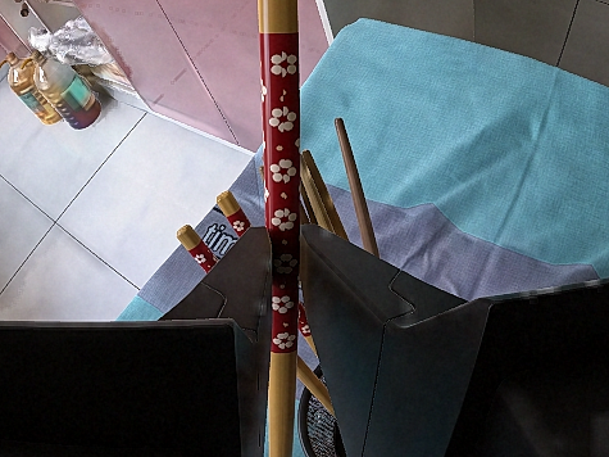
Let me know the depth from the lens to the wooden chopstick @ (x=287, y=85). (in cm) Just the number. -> 9
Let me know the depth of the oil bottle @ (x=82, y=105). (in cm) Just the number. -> 163
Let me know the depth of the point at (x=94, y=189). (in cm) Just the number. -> 155
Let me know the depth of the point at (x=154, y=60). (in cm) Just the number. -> 121
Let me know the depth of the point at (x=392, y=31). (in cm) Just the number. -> 53
